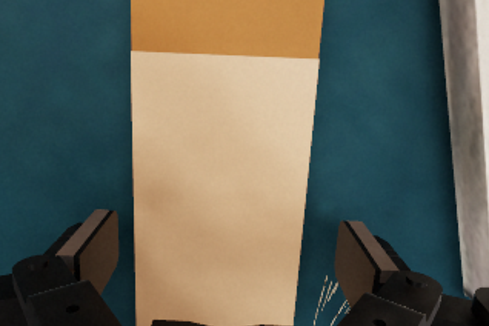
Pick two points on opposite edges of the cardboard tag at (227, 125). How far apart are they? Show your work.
Actual span ~ 6.7 cm
Edge pixels: (132, 125), (311, 125)
Span in pixels = 311 - 132 = 179 px
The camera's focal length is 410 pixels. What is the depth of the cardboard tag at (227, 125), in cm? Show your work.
Depth = focal length * actual span / span in pixels = 410 * 6.7 / 179 = 15.3 cm
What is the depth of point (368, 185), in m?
0.163
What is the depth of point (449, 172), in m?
0.162
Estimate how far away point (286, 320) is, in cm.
17.7
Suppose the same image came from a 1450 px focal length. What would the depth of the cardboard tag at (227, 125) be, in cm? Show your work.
Depth = focal length * actual span / span in pixels = 1450 * 6.7 / 179 = 54.3 cm
